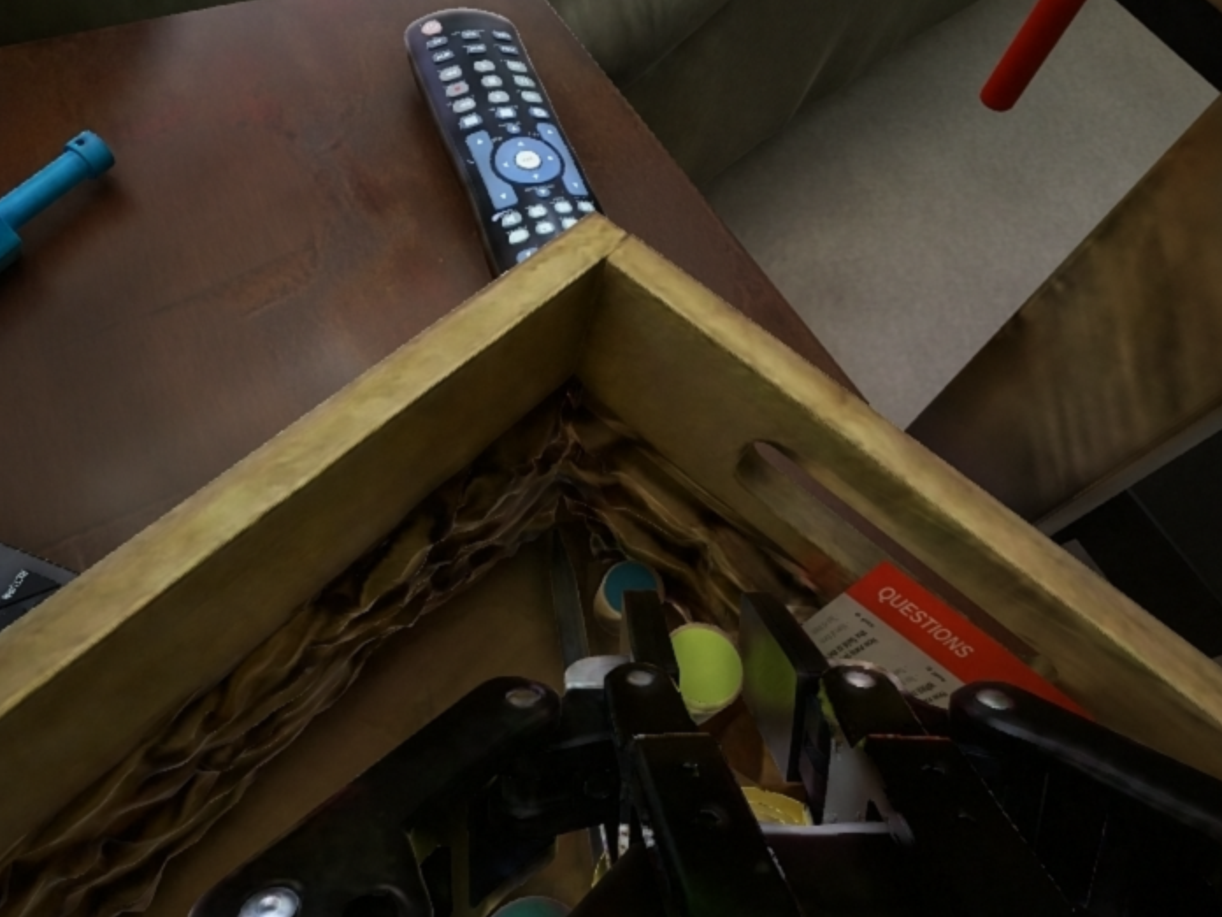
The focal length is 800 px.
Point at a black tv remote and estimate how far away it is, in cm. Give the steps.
Position in the image: (464, 65)
Edges: (444, 155), (550, 103)
Span in the image = sqrt((550 - 444)^2 + (155 - 103)^2) = 118 px
Actual span ≈ 4.9 cm
Depth = focal length * actual span / span in the image = 800 * 4.9 / 118 = 33.2 cm
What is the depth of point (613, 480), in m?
0.21
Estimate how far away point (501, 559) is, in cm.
25.0
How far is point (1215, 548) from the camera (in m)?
0.76
